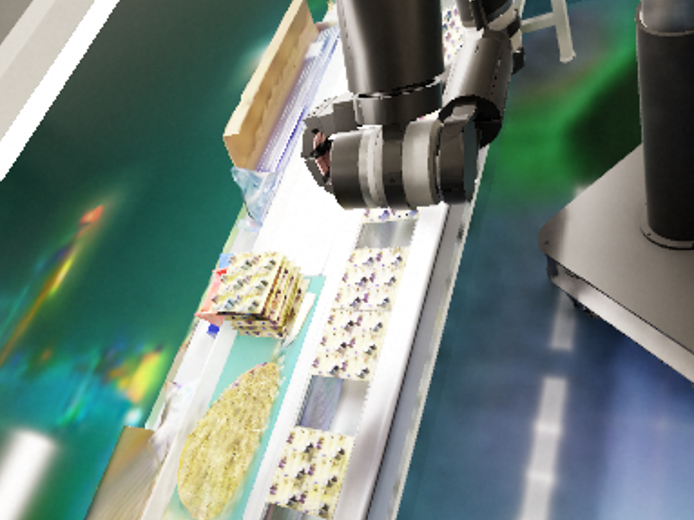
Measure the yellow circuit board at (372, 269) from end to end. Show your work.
Real span ≈ 13.9 cm
Endpoints: (361, 309), (379, 248)
Span in the image = √((379 − 361)² + (309 − 248)²) = 64 px
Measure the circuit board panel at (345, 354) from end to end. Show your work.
Real span ≈ 14.0 cm
Endpoints: (339, 378), (358, 312)
Span in the image = √((358 − 339)² + (378 − 312)²) = 69 px
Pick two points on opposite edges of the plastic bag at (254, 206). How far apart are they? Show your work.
Real span ≈ 15.6 cm
Endpoints: (252, 231), (258, 172)
Span in the image = √((258 − 252)² + (231 − 172)²) = 59 px
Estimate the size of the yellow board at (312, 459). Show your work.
Real span ≈ 15.2 cm
Endpoints: (298, 510), (320, 431)
Span in the image = √((320 − 298)² + (510 − 431)²) = 82 px
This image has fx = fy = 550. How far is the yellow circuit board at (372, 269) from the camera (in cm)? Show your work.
Depth = focal length × real span ÷ span in the image = 550 × 13.9 ÷ 64 = 119.5 cm
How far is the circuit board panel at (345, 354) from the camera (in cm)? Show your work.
Depth = focal length × real span ÷ span in the image = 550 × 14.0 ÷ 69 = 111.6 cm
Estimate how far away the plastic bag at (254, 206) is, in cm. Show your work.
Depth = focal length × real span ÷ span in the image = 550 × 15.6 ÷ 59 = 145.4 cm
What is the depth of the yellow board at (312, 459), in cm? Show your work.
Depth = focal length × real span ÷ span in the image = 550 × 15.2 ÷ 82 = 102.0 cm
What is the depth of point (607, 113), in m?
2.06
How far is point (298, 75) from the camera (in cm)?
166.2
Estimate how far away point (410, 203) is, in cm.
65.1
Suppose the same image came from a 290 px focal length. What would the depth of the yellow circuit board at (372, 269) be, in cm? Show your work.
Depth = focal length × real span ÷ span in the image = 290 × 13.9 ÷ 64 = 63.0 cm
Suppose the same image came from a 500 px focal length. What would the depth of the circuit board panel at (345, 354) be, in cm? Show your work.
Depth = focal length × real span ÷ span in the image = 500 × 14.0 ÷ 69 = 101.4 cm
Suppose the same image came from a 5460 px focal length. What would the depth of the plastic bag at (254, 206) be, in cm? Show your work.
Depth = focal length × real span ÷ span in the image = 5460 × 15.6 ÷ 59 = 1443.7 cm
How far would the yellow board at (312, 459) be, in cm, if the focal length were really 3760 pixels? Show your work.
Depth = focal length × real span ÷ span in the image = 3760 × 15.2 ÷ 82 = 697.0 cm
